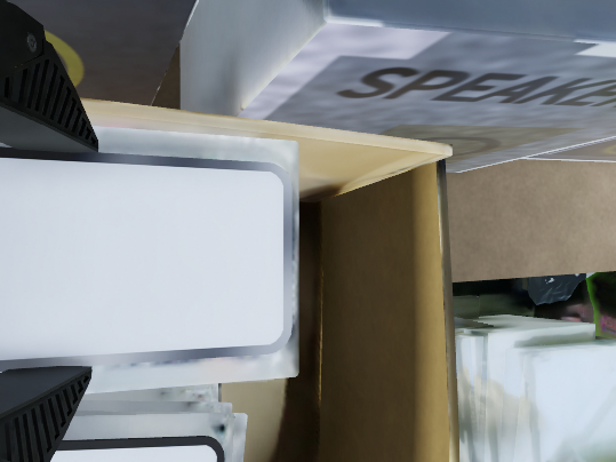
Question: At what distance from the camera does the surface at (116,86) appear? Spell it out.
Answer: Four hundred eleven millimetres

Question: How much is the distance from the surface at (416,388) to the surface at (436,62)? Spell it out.
Answer: One hundred ninety millimetres

Question: When you look at this photo, can you tell me which of the two, the surface at (295,297) or the surface at (416,388), is positioned farther away from the camera that took it?
Answer: The surface at (416,388)

Question: The surface at (436,62) or the surface at (413,232), farther from camera?
Answer: The surface at (413,232)

